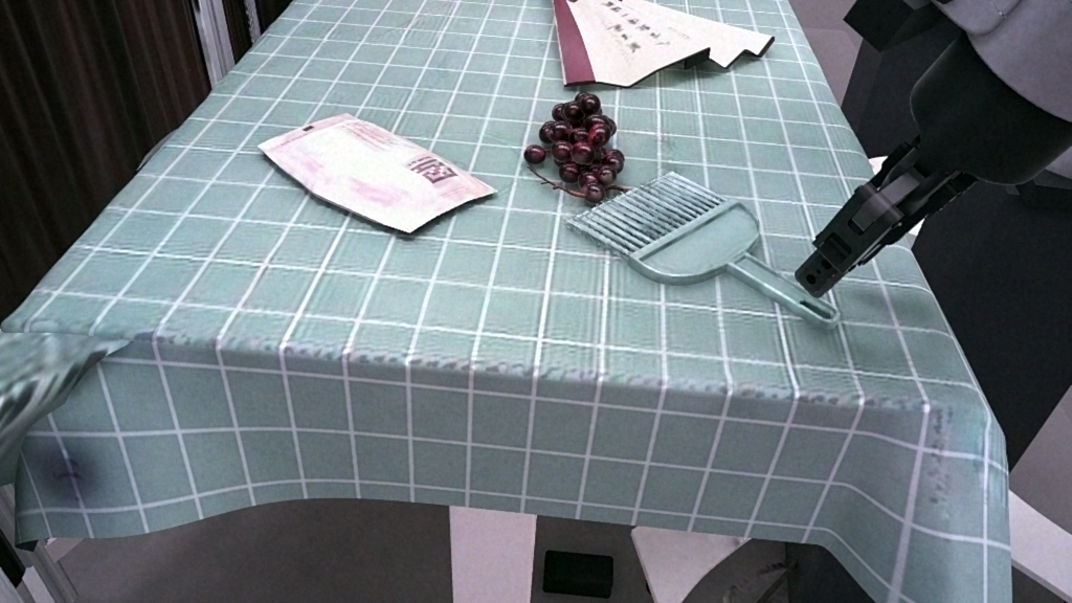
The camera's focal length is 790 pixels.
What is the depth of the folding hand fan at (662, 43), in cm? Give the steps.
Physical size ≈ 23.3 cm
Edge pixels: (559, 43), (771, 43)
Size in the image = 771 - 559 = 212 px
Distance = focal length × physical size / size in the image = 790 × 23.3 / 212 = 86.8 cm
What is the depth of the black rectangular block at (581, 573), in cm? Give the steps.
Physical size ≈ 9.9 cm
Edge pixels: (543, 570), (613, 577)
Size in the image = √((613 - 543)² + (577 - 570)²) = 70 px
Distance = focal length × physical size / size in the image = 790 × 9.9 / 70 = 111.7 cm
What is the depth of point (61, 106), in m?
0.81
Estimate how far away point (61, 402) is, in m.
0.48
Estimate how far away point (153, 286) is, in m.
0.51
